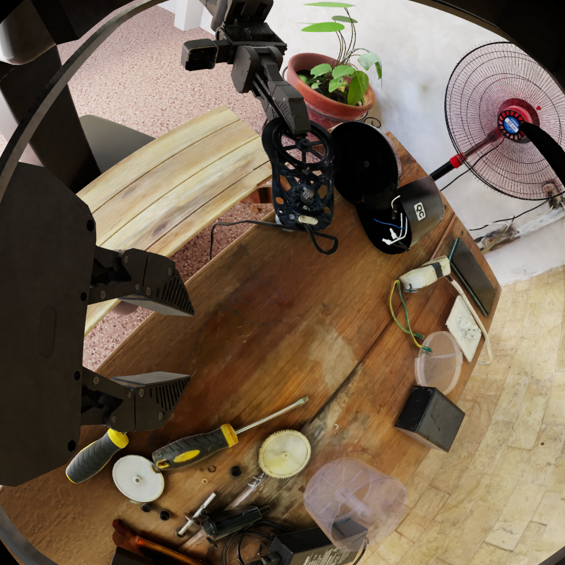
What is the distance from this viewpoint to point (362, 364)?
1.160 ft

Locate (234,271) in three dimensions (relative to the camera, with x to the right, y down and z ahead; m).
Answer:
(-0.059, -0.013, 0.326)

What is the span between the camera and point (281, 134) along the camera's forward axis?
12.46 inches

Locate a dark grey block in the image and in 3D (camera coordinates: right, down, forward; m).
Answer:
(438, 418), at (0.232, 0.201, 0.319)

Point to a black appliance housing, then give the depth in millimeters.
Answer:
[394, 233], 343 millimeters

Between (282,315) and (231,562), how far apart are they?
1.220 ft

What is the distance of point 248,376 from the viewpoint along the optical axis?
303mm

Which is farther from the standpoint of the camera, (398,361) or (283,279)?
(398,361)

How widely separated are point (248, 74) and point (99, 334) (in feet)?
3.287

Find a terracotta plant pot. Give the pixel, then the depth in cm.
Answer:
[339, 90], 113.0 cm

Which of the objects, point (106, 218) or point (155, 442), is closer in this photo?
point (155, 442)

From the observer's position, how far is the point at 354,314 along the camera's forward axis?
1.201ft

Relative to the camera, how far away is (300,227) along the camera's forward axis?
0.293 meters

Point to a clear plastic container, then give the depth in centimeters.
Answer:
(376, 499), 28.5 centimeters

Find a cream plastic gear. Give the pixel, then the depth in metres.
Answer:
(285,445), 0.285 metres

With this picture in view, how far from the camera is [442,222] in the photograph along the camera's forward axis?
1.584ft

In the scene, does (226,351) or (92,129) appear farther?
(92,129)

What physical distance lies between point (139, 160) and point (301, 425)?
0.769 m

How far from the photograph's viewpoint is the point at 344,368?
0.344m

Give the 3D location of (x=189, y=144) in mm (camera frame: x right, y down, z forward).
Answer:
(-279, -417, 711)

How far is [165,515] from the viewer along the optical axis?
0.736 ft

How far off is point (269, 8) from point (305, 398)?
62.6 cm
